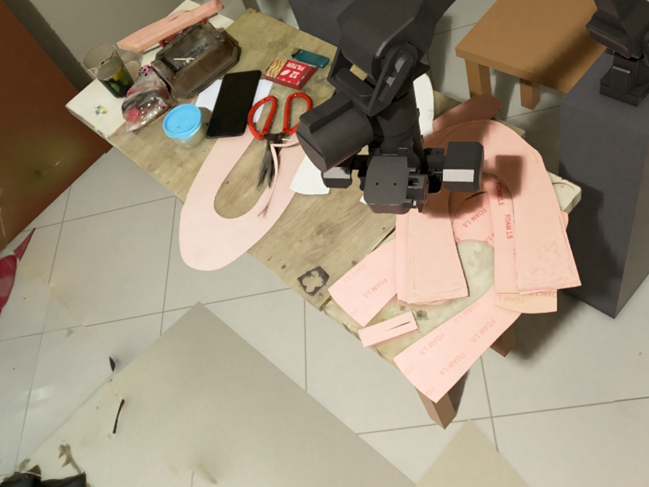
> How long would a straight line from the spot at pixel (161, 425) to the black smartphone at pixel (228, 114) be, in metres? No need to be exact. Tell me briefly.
That's roughly 0.8 m.
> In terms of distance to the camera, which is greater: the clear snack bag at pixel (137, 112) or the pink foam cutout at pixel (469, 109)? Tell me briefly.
The clear snack bag, I'd say.
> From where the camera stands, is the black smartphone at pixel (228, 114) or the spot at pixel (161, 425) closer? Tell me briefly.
The nearer one is the black smartphone at pixel (228, 114).
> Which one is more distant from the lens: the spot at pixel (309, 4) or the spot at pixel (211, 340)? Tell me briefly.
Probably the spot at pixel (211, 340).
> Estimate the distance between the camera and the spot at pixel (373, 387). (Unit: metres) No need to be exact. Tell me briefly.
1.5 m from the camera.
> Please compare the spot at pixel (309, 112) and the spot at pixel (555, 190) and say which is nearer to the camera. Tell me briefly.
It's the spot at pixel (309, 112).
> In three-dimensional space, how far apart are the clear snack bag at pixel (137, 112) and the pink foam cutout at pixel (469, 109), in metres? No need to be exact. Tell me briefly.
Straight line: 0.6 m.
